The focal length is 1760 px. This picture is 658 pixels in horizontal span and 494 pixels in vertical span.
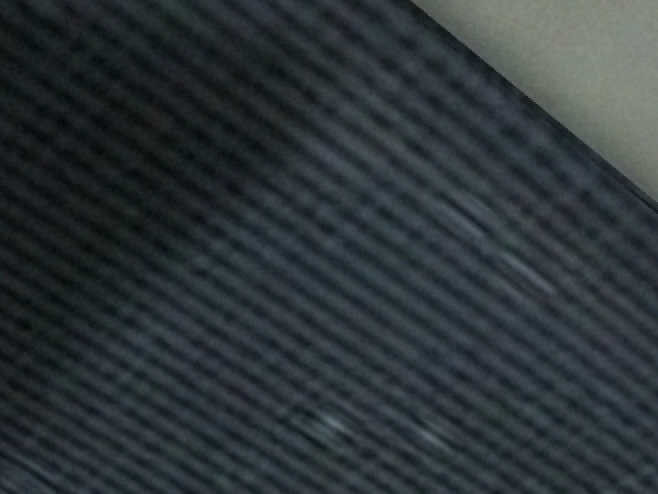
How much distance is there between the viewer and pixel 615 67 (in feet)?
0.58

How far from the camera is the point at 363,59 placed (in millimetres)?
174

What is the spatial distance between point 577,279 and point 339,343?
28 mm

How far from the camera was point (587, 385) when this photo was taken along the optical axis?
0.662 feet

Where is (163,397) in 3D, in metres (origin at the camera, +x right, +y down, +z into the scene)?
(-0.019, 0.018, 0.207)

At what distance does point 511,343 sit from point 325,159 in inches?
1.28

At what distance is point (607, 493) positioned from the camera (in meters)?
0.21

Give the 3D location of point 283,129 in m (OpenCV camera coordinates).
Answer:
(-0.005, -0.012, 0.181)

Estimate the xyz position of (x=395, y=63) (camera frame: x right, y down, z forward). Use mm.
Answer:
(7, -18, 174)

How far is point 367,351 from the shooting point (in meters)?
0.20

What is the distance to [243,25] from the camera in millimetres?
173

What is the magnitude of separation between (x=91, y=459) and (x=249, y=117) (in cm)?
5.6

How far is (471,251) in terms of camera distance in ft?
0.62

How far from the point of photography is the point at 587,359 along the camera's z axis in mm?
199

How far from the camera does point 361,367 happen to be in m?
0.20

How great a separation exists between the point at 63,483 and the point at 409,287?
0.177 feet
